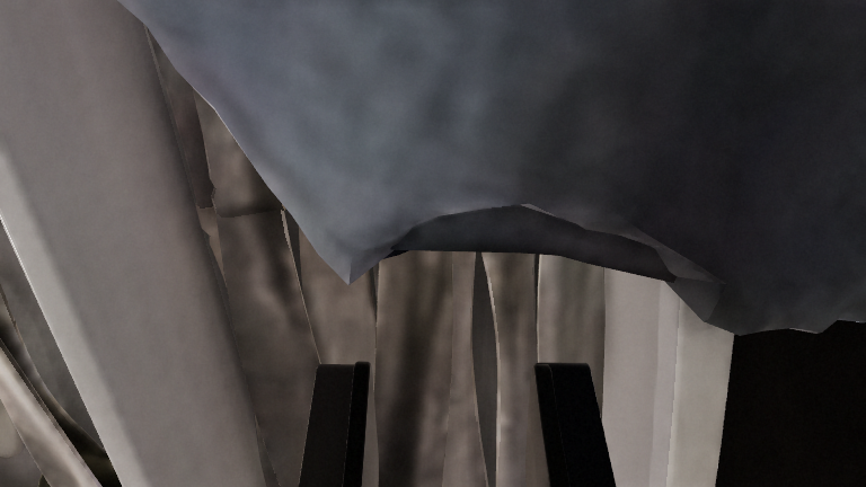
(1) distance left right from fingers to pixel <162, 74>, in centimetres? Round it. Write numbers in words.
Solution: five centimetres to the left
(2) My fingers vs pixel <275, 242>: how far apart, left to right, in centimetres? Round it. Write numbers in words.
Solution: three centimetres to the left
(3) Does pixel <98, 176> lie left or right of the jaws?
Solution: left
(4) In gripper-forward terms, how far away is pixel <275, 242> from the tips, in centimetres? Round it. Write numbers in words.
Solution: five centimetres
